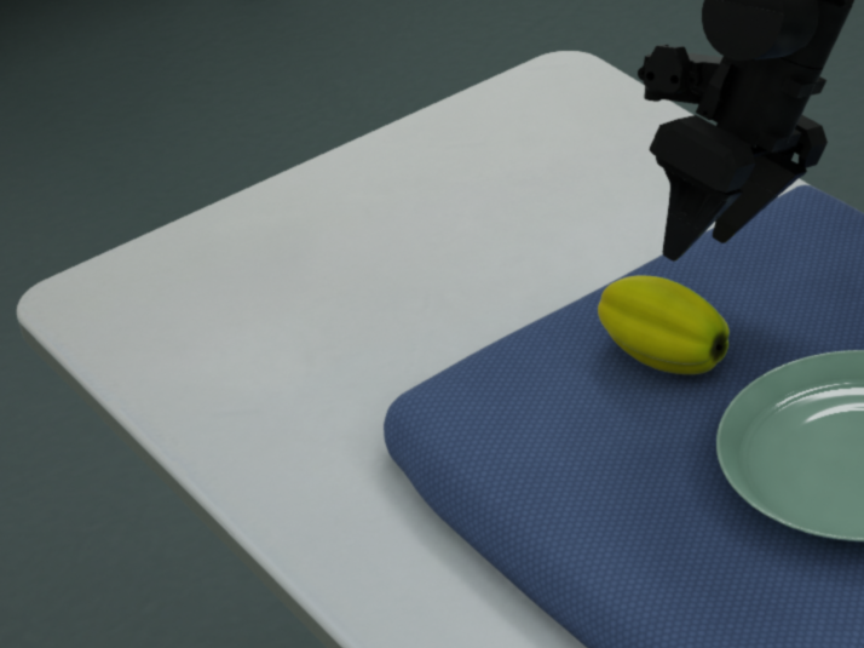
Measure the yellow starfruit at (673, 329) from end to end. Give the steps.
True size: about 9.9 cm
Edge pixels: (602, 294), (724, 355)
Apparent size = sqrt((724 - 602)^2 + (355 - 294)^2) = 136 px
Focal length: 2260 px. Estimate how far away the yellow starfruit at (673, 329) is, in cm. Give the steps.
Depth = focal length * true size / apparent size = 2260 * 9.9 / 136 = 164.5 cm
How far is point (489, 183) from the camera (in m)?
1.94
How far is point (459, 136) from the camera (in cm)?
200.6
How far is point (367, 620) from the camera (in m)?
1.53
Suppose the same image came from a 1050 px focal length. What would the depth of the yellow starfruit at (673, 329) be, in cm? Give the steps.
Depth = focal length * true size / apparent size = 1050 * 9.9 / 136 = 76.4 cm
